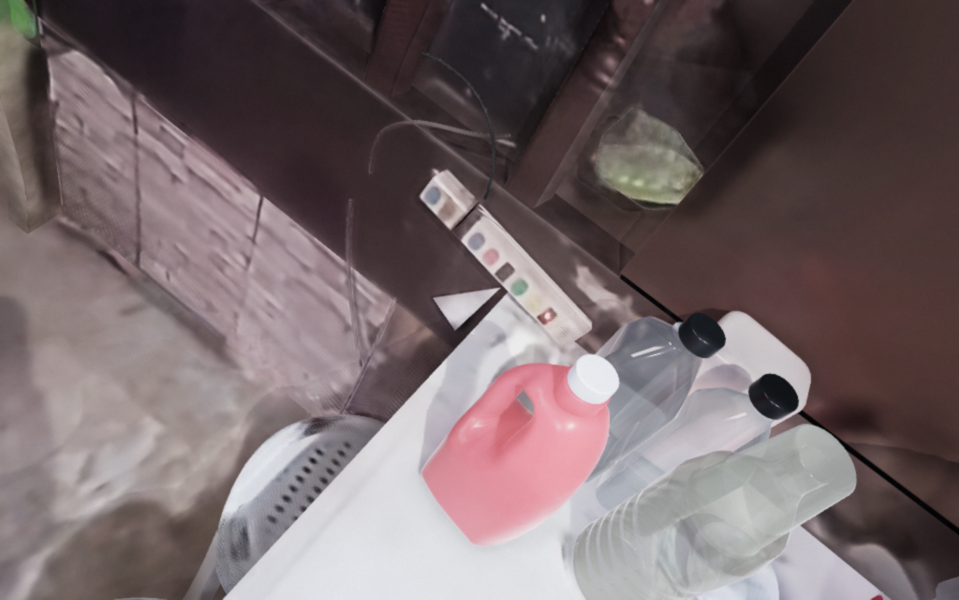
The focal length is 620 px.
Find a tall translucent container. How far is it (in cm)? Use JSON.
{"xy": [774, 486], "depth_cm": 45.6}
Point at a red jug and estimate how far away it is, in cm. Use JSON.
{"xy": [538, 466], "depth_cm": 51.1}
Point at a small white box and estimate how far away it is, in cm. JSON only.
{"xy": [449, 187], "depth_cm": 80.7}
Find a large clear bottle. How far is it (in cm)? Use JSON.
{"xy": [668, 560], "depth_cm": 52.8}
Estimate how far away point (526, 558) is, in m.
0.645
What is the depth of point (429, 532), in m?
0.623
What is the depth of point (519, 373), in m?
0.542
